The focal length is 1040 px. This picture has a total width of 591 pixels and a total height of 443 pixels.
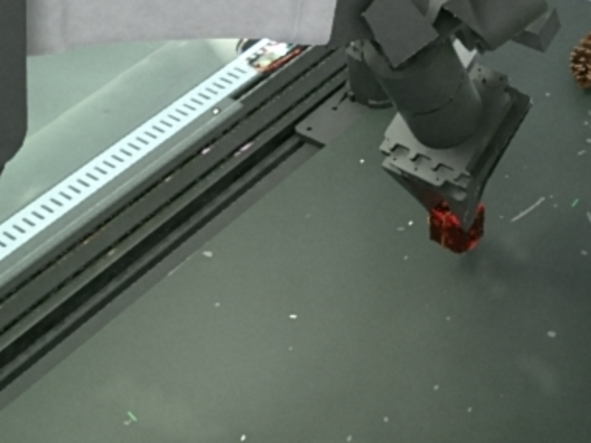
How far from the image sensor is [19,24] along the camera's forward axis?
1.797 ft

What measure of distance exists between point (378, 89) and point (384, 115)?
0.089ft

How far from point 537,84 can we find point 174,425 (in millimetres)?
518

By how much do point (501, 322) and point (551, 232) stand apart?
0.114m

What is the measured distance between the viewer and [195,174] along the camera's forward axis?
1.016 meters

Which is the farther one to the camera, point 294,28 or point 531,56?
point 531,56

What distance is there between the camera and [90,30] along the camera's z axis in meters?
0.585

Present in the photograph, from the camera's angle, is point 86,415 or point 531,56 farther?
point 531,56

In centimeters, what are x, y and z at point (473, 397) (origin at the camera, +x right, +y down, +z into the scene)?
(13.5, 13.4, 78.6)

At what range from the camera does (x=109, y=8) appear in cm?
58.2

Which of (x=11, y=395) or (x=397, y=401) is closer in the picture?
(x=397, y=401)

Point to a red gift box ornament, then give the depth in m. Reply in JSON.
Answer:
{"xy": [461, 243], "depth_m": 0.847}

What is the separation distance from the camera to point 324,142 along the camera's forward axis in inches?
40.80

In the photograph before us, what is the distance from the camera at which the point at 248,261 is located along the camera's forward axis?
92.5cm

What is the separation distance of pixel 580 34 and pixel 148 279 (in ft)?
1.760

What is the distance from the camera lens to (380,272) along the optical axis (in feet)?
2.933

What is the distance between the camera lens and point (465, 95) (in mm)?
728

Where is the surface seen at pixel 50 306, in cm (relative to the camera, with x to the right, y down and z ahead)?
(-20.7, 7.3, 91.0)
